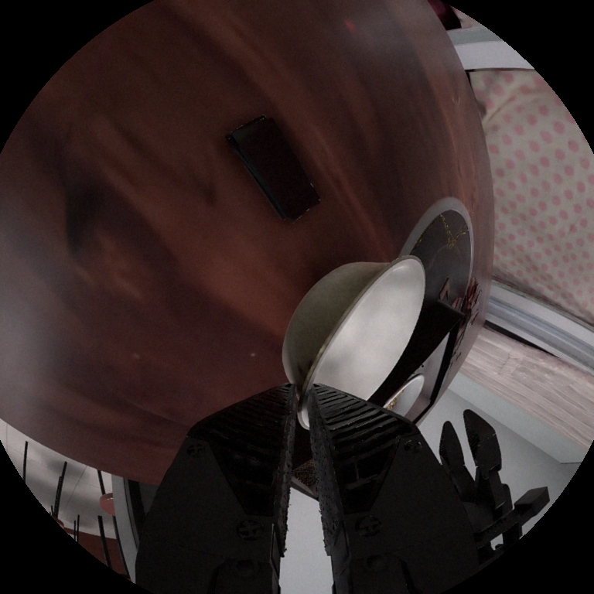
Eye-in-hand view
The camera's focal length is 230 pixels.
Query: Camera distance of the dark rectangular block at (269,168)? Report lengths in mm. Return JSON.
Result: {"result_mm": 98}
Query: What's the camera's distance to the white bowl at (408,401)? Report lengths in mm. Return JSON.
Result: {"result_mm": 247}
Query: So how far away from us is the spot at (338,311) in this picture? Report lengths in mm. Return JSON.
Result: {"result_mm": 86}
